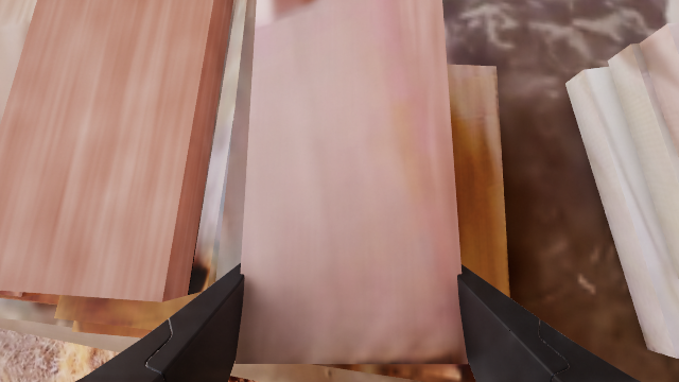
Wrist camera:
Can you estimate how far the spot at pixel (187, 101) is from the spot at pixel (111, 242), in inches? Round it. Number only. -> 2
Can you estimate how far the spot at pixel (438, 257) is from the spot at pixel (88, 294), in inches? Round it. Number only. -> 5
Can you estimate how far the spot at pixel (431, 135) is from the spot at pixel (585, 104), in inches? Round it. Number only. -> 8
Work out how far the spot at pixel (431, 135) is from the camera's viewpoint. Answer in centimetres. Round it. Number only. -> 12
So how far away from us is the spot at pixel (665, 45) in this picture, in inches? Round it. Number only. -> 8
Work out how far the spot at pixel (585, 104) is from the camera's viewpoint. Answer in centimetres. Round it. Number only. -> 24
